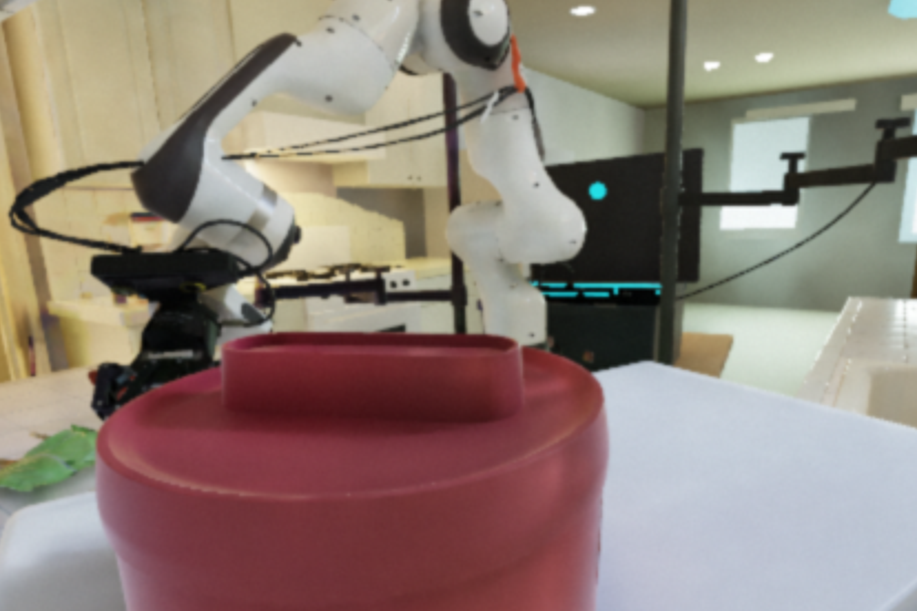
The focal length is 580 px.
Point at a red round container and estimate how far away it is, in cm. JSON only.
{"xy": [291, 519], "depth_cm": 9.2}
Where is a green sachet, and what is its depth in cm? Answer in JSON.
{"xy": [60, 441], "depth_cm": 76.2}
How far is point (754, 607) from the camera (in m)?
0.154
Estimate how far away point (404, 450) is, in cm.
11.8
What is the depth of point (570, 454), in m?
0.113
